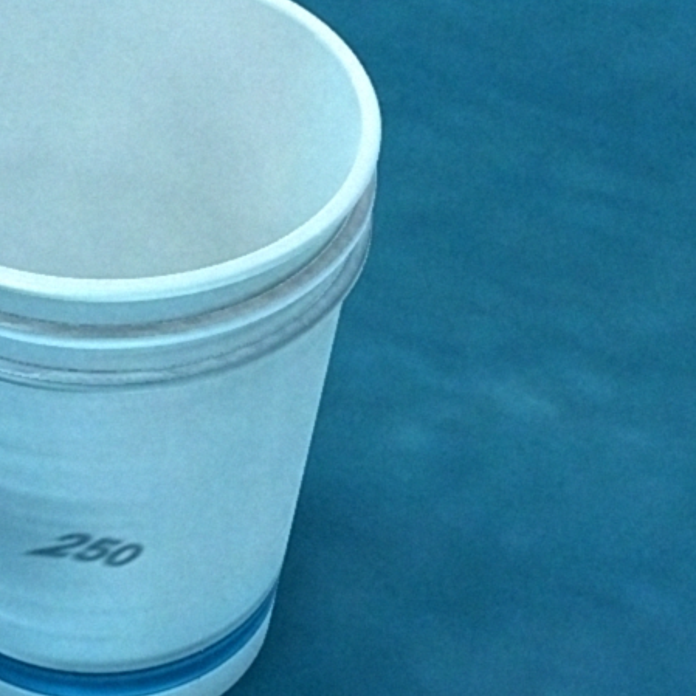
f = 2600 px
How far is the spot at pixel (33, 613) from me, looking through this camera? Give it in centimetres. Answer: 36
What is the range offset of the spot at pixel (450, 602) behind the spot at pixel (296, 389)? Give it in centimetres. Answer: 6
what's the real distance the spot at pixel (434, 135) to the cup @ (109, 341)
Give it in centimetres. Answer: 19
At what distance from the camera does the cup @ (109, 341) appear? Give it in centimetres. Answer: 32
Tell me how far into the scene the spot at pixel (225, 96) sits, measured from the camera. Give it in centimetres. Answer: 37
